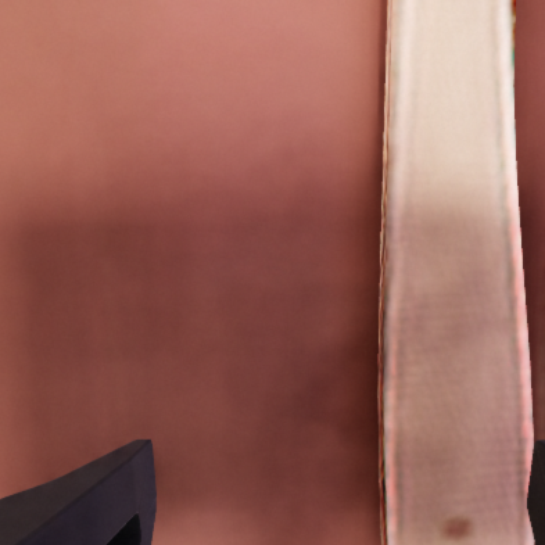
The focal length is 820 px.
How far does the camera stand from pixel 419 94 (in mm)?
165

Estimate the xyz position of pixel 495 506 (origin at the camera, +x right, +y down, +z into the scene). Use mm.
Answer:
(48, 50, 172)

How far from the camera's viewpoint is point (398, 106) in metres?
0.165

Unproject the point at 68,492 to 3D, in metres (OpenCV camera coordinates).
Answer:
(-0.026, 0.028, 0.104)

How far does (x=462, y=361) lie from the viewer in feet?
0.554

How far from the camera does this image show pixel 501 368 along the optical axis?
6.69 inches

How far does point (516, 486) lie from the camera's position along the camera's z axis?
17.2 centimetres

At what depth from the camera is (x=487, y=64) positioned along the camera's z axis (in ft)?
0.543

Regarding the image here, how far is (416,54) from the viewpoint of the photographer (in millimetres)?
164

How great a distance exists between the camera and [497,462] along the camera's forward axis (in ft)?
0.561

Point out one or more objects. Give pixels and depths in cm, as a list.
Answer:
- wooden rice paddle [455, 531]: 17.1 cm
